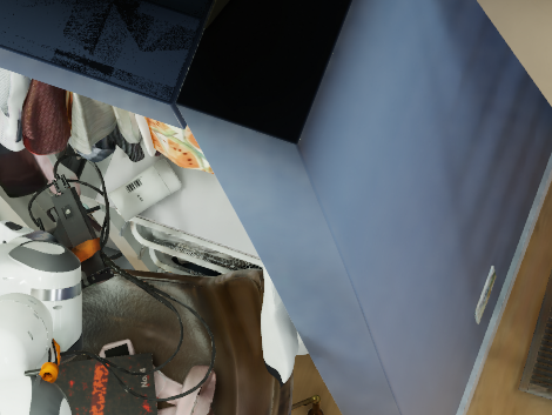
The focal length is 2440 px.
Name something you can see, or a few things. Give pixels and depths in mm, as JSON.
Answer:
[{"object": "basket drawer", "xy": [161, 246], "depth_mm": 4351}]

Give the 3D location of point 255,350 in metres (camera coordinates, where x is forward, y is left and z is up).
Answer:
(4.184, 0.035, -0.245)

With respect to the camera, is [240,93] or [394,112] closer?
[240,93]

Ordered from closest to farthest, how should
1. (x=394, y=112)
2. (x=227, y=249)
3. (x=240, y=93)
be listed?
(x=240, y=93) → (x=394, y=112) → (x=227, y=249)

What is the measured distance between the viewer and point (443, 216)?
354.7 centimetres

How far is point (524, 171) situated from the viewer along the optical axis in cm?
446.0

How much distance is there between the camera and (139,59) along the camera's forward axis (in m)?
2.449

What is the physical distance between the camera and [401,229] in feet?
10.377

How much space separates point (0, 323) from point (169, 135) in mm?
385

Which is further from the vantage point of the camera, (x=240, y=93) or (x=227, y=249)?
(x=227, y=249)

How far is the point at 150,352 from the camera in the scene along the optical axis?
4487 mm

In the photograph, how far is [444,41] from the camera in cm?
298.8

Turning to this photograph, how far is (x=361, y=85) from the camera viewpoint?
2.531m

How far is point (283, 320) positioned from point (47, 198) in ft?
4.142

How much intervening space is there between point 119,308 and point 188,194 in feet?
1.507

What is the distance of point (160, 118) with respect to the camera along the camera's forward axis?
94.92 inches

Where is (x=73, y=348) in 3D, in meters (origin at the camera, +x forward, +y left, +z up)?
(3.742, 0.310, -0.216)

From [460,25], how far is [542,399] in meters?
1.891
